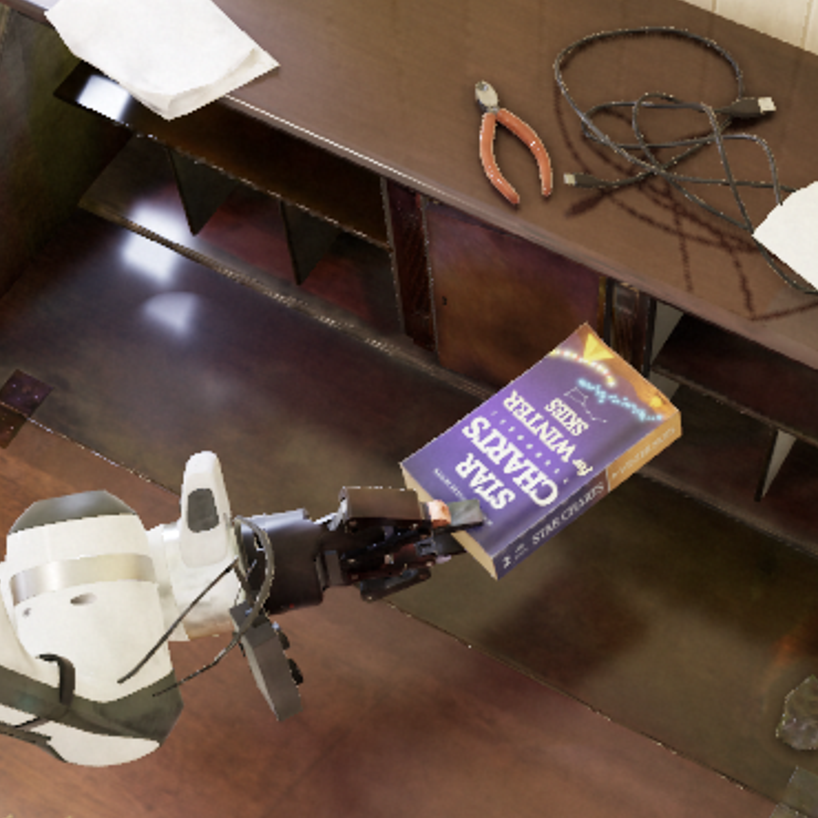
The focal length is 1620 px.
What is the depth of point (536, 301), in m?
1.344
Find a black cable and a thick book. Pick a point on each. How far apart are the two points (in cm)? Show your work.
Black cable: at (759, 107), depth ≈ 128.8 cm
Thick book: at (571, 430), depth ≈ 123.2 cm
Gap in the image plane ≈ 30.3 cm
Depth gap = 128.8 - 123.2 = 5.6 cm
Distance = √(gap in the image plane² + depth gap²) = √(30.3² + 5.6²) = 30.8 cm
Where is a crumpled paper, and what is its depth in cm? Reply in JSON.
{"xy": [153, 45], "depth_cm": 133.3}
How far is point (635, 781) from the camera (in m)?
1.331
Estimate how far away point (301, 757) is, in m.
1.349
